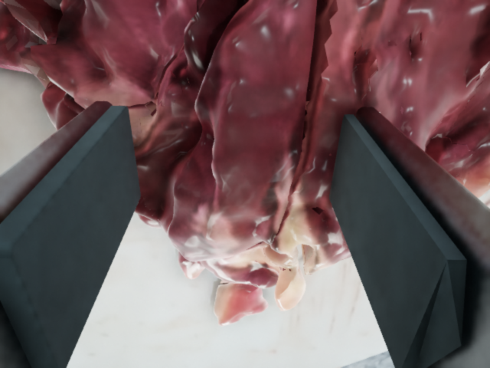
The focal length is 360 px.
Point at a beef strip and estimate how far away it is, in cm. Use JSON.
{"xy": [258, 57], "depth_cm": 6.3}
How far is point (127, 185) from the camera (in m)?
0.071
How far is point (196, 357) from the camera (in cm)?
22.3
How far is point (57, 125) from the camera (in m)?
0.111
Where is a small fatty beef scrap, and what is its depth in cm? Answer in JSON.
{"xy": [242, 302], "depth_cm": 18.8}
